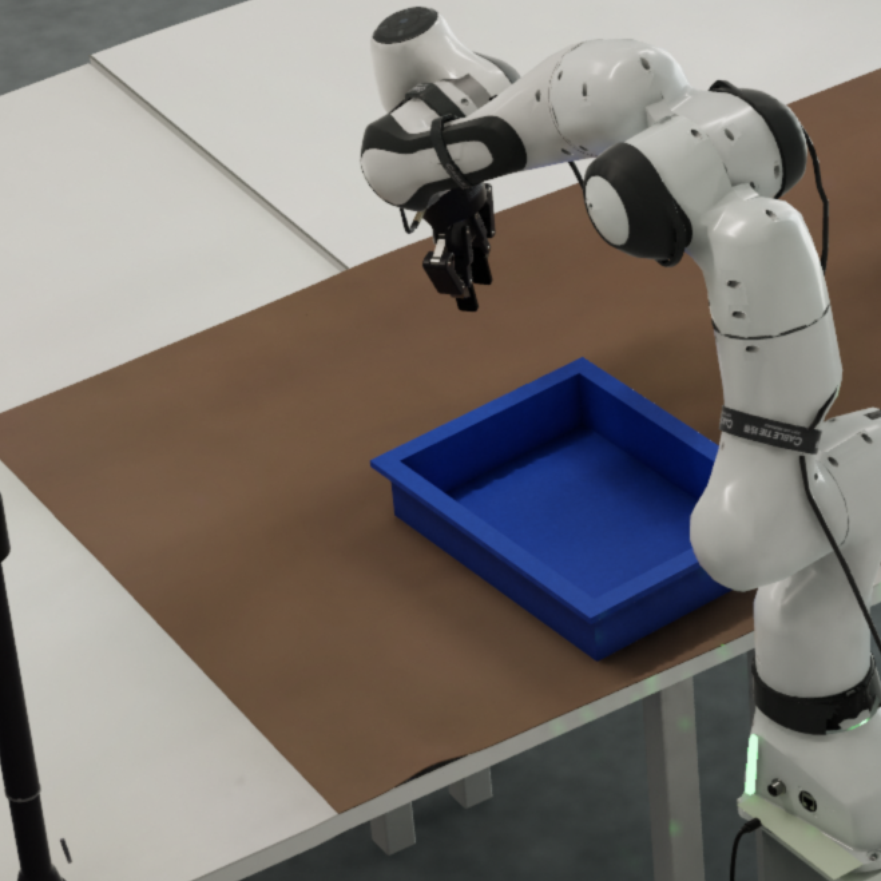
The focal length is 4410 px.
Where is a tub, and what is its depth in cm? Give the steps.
Location: (554, 456)
Edge pixels: (469, 568), (716, 444)
Size in pixels = √((716 - 469)² + (568 - 444)²) = 276 px
Real size ≈ 28.5 cm
Depth = focal length · real size / size in pixels = 4410 · 28.5 / 276 = 455.4 cm
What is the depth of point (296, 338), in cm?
484.6
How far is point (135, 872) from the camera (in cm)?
412.6
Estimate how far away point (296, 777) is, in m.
4.227
